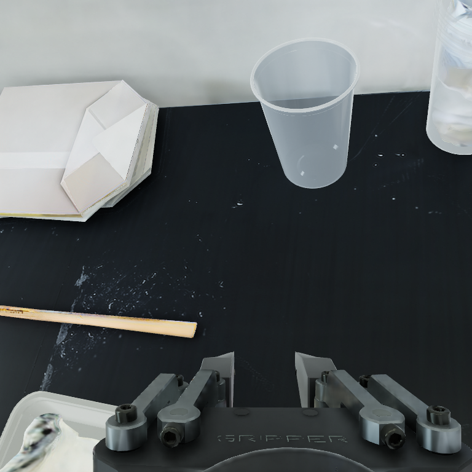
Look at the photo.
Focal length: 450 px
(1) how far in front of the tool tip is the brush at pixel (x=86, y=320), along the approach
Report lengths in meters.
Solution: 0.160m
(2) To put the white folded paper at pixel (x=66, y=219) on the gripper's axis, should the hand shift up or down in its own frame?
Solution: Up
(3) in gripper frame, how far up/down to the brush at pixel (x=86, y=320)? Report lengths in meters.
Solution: Down: 0.014m
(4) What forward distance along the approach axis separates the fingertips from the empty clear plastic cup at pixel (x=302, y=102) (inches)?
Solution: 7.6in
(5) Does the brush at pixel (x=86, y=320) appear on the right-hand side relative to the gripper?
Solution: No
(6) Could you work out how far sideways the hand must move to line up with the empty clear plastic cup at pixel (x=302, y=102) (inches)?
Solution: Right: 1.7in
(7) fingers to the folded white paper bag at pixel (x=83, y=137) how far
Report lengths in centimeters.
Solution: 34.9cm
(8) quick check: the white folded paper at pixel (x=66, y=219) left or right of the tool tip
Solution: Left
